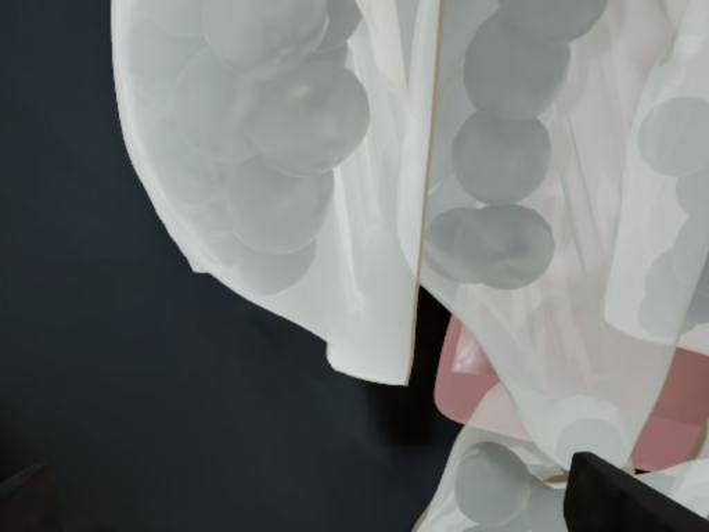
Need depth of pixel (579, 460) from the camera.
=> It's about 103 mm away.
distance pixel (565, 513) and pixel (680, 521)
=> About 33 mm apart.
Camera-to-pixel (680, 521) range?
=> I'd say 79 mm.
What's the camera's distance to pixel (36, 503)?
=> About 97 mm from the camera.
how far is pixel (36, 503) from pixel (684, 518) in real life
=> Around 96 mm.
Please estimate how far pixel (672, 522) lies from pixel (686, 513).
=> Around 4 mm, point to point.
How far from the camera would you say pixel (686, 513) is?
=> Its depth is about 81 mm.
